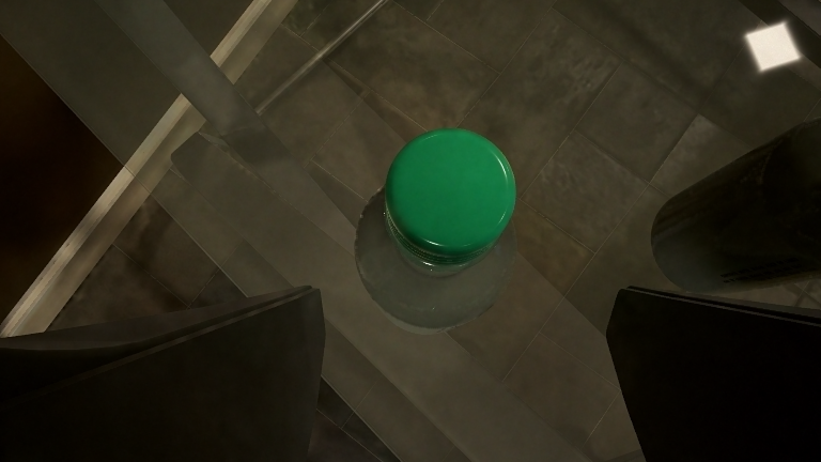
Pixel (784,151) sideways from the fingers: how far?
right: 10.1 centimetres
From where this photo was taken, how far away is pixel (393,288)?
approximately 17.5 centimetres
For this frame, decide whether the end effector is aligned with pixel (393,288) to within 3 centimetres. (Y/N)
N
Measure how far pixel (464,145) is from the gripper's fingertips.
approximately 3.4 centimetres
